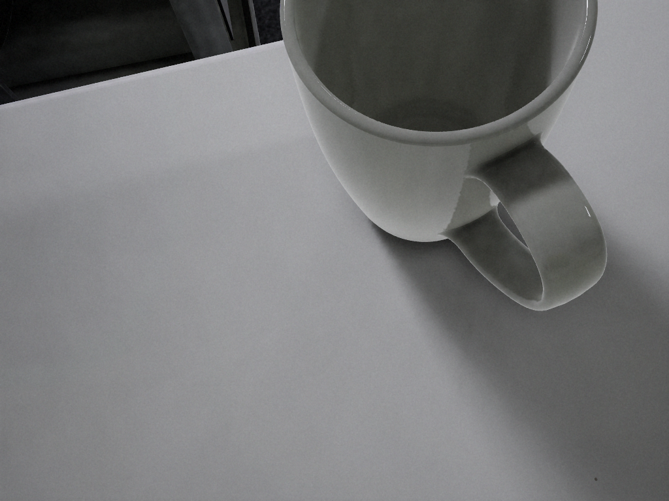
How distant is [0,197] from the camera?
289 mm

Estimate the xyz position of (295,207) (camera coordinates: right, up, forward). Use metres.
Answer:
(-0.013, 0.015, 0.279)

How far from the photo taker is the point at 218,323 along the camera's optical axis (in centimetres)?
26.9

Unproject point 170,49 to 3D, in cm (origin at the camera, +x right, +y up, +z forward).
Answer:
(-21.7, 26.8, 107.7)

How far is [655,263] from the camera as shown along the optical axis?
0.864 ft

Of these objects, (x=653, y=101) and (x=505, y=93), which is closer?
(x=505, y=93)

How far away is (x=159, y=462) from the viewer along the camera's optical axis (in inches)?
10.12

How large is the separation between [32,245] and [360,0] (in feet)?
0.472

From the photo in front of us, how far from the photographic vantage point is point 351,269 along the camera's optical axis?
271mm

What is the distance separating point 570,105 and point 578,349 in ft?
0.282

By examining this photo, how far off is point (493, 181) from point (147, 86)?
0.163 metres

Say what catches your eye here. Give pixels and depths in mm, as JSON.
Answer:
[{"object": "white mug", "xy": [422, 113], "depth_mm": 277}]

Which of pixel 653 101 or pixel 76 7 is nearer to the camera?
pixel 653 101

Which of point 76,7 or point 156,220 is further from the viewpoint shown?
point 76,7

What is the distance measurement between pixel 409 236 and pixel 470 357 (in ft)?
0.143

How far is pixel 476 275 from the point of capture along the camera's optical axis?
10.51 inches

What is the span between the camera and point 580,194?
0.176m

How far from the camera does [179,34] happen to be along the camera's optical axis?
1048 mm
